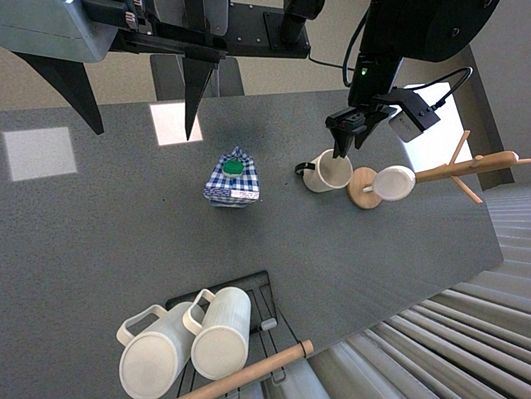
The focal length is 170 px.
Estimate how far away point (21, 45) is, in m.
0.077
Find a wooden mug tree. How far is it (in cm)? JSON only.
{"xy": [503, 160], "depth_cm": 25.2}
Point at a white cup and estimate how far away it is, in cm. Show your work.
Position in the image: (339, 175)
Edges: (317, 157), (332, 188)
Apparent size = √((332 - 317)² + (188 - 157)²) = 34 px
Actual size ≈ 8.3 cm
Depth = focal length · actual size / apparent size = 170 · 8.3 / 34 = 41.5 cm
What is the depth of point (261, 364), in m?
0.226
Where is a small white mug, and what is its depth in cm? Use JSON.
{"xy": [392, 183], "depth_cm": 34.6}
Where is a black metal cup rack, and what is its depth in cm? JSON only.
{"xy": [247, 372], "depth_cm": 22.0}
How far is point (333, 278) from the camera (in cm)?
45.9
